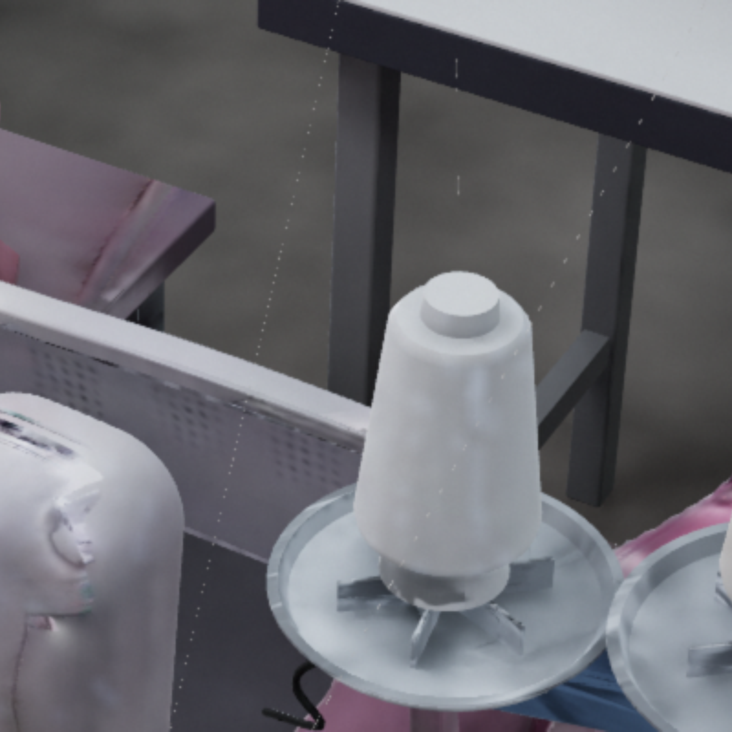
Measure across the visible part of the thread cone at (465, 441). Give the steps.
True size ~ 6.0 cm
Edges: (366, 441), (538, 441)
Size in the image = 538 - 366 = 172 px
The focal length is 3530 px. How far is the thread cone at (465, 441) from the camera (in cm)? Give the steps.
Distance = focal length * true size / size in the image = 3530 * 6.0 / 172 = 123.1 cm
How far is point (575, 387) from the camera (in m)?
2.826
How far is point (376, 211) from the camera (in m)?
2.319
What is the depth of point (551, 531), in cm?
133.2
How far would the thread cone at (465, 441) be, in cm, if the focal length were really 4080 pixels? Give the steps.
Distance = focal length * true size / size in the image = 4080 * 6.0 / 172 = 142.3 cm
